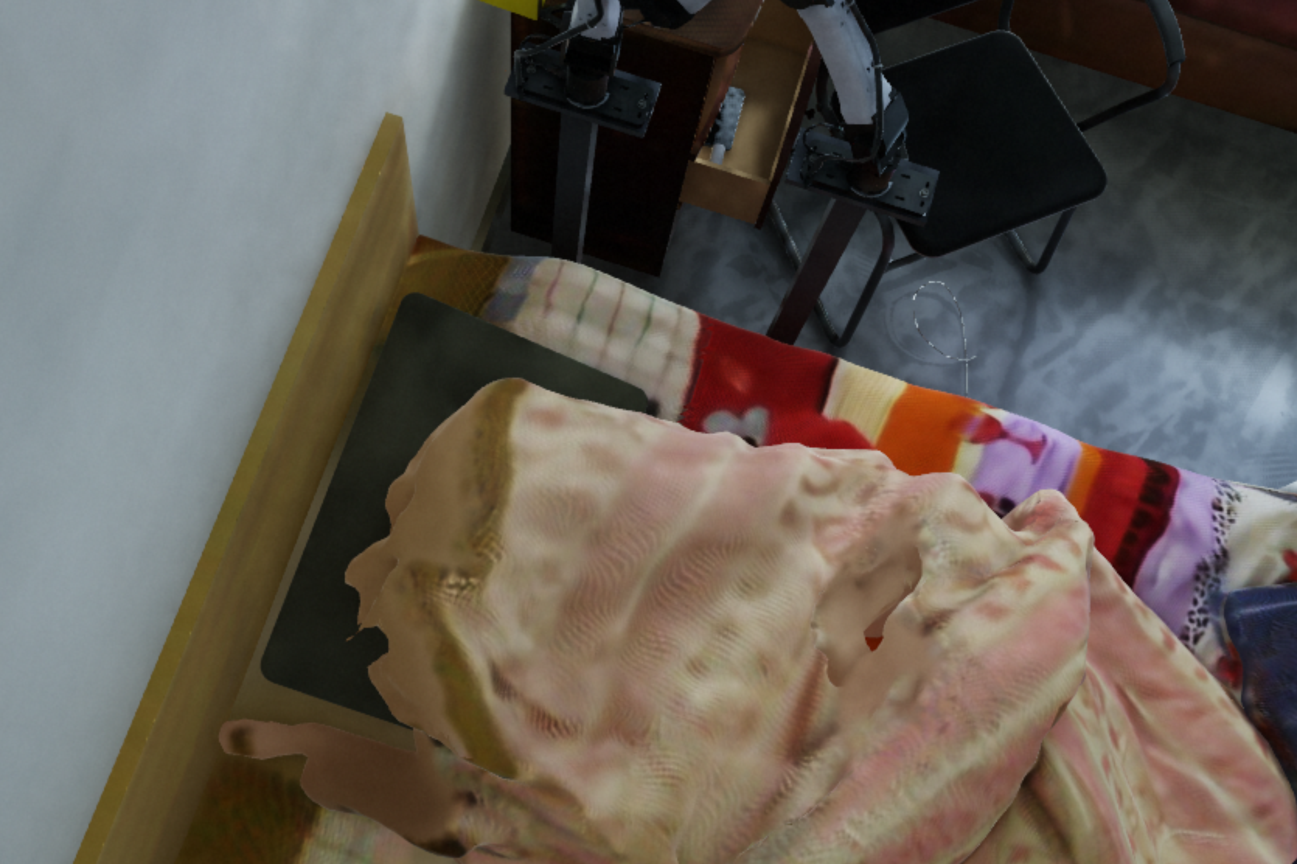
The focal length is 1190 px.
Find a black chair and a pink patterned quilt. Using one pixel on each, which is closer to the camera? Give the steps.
Black chair: pixel (999, 171), depth ≈ 223.2 cm
Pink patterned quilt: pixel (656, 712), depth ≈ 152.7 cm
Depths: 152.7 < 223.2
Closer to the camera: pink patterned quilt
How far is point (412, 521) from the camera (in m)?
1.499
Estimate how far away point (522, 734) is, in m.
1.470
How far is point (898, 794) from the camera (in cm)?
144.7
